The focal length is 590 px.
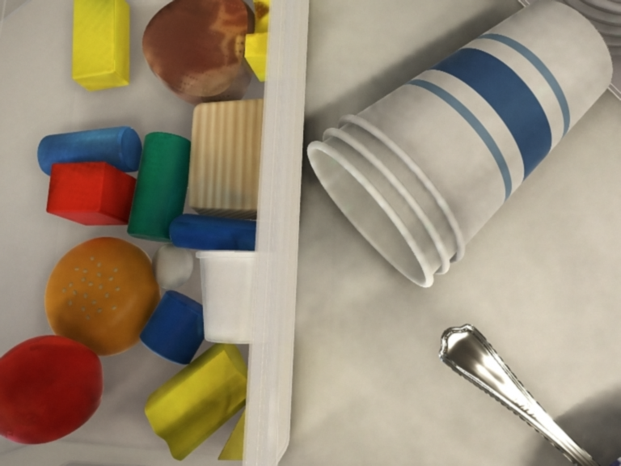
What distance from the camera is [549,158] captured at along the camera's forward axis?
12.55 inches

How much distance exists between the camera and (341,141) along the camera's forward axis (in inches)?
10.39

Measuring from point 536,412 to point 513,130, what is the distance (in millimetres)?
121

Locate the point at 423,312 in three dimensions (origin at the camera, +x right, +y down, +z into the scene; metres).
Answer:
(0.061, 0.043, 0.317)

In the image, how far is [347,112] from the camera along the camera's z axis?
35.0 centimetres

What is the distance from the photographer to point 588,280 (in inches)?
11.91

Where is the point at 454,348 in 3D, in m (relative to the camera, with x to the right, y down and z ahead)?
(0.061, 0.048, 0.248)

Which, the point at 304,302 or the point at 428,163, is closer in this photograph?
the point at 428,163

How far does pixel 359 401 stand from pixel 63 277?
181mm

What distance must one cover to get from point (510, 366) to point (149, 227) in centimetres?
20.7

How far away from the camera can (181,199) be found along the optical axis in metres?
0.342

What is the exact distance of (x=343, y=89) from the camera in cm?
35.3

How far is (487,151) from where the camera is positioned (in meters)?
0.255

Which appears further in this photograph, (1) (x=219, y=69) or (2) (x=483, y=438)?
(1) (x=219, y=69)

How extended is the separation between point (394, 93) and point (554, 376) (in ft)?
0.533

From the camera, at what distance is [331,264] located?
1.095ft

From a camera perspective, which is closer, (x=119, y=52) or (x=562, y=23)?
(x=562, y=23)

